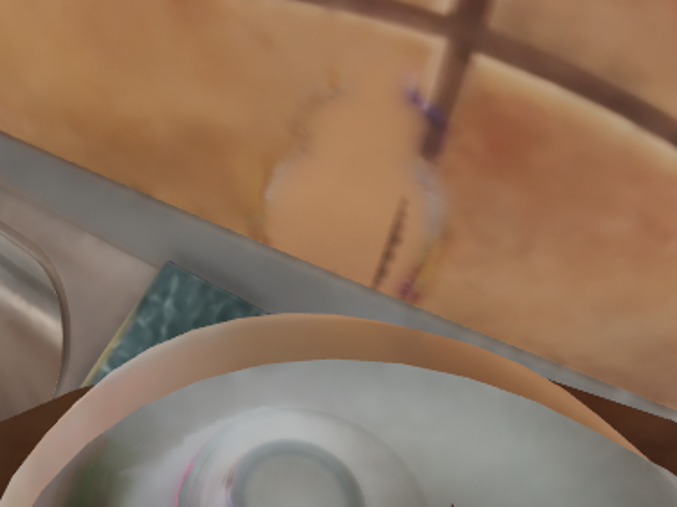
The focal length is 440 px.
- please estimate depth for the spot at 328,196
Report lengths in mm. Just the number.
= 166
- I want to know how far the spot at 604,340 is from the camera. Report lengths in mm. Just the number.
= 168
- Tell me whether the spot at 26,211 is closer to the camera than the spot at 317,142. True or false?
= False
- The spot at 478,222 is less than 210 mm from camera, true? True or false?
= True
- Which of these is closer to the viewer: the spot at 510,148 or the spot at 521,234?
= spot at 510,148
